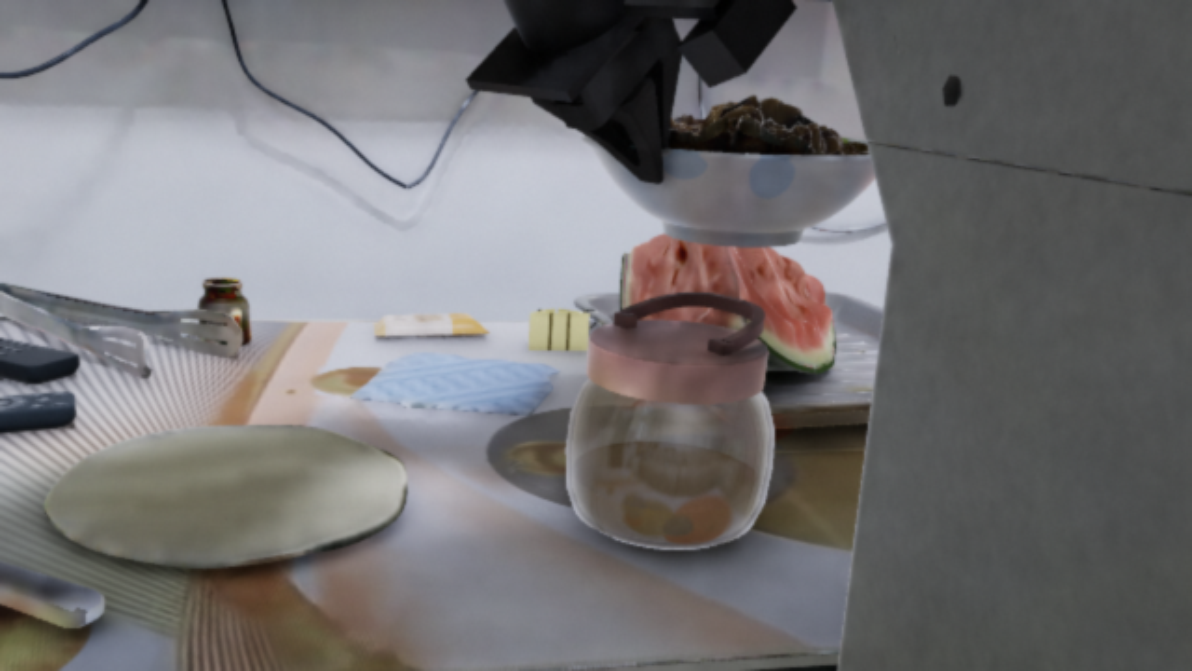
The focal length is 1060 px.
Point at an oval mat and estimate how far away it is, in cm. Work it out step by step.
Position in the image: (157, 496)
Opposite edges: (47, 496), (405, 496)
Size in pixels = 405 - 47 = 358 px
Physical size ≈ 18.1 cm
Depth = focal length × physical size / size in pixels = 1060 × 18.1 / 358 = 53.6 cm
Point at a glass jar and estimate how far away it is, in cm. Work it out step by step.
Position in the image: (617, 457)
Opposite edges: (566, 459), (770, 475)
Size in pixels = √((770 - 566)² + (475 - 459)²) = 205 px
Physical size ≈ 10.5 cm
Depth = focal length × physical size / size in pixels = 1060 × 10.5 / 205 = 54.3 cm
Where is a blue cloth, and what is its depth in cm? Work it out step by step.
Position in the image: (427, 383)
Opposite edges: (372, 376), (552, 389)
Size in pixels = √((552 - 372)² + (389 - 376)²) = 180 px
Physical size ≈ 13.5 cm
Depth = focal length × physical size / size in pixels = 1060 × 13.5 / 180 = 79.5 cm
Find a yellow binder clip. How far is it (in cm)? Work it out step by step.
Position in the image: (548, 338)
Opposite edges: (528, 328), (590, 328)
Size in pixels = 590 - 528 = 62 px
Physical size ≈ 5.2 cm
Depth = focal length × physical size / size in pixels = 1060 × 5.2 / 62 = 88.9 cm
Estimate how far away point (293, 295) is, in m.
1.08
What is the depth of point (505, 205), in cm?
111.4
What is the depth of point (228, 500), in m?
0.55
